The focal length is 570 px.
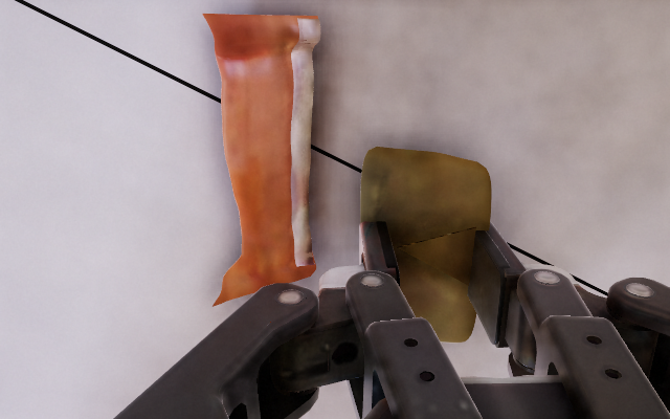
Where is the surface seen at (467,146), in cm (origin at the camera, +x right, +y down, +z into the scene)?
(4.2, -2.0, 18.0)

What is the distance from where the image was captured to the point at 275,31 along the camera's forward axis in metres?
0.15

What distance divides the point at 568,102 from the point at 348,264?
87 mm

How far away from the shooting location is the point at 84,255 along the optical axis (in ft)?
0.63

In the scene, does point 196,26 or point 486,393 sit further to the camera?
point 196,26

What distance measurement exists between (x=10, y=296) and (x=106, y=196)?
2.08 inches

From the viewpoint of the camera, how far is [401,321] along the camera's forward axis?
0.11m

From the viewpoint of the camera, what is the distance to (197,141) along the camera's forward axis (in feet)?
0.58

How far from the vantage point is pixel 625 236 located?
0.637ft

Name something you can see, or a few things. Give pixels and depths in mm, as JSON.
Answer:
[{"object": "orange sachet", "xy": [265, 96], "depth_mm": 161}]

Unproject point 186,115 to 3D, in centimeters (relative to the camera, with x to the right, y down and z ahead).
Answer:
(-4.5, -2.8, 17.4)

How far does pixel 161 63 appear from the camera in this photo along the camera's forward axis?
168mm

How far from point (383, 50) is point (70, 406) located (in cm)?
17.3

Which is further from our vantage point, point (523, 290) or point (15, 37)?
point (15, 37)

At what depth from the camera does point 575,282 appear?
0.14 m

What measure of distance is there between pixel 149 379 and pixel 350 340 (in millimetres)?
118

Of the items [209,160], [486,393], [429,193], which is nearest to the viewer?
[486,393]

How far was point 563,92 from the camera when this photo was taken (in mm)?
174
